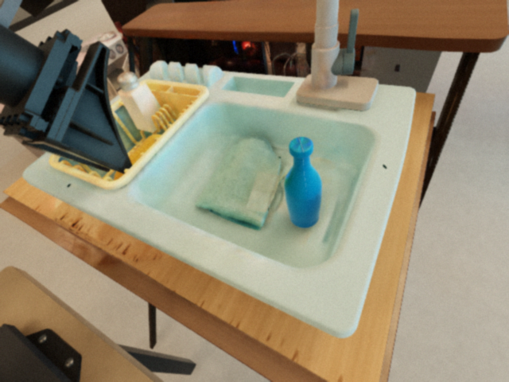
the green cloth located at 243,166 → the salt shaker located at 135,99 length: 7 inches
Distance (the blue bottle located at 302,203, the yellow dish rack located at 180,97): 9 inches
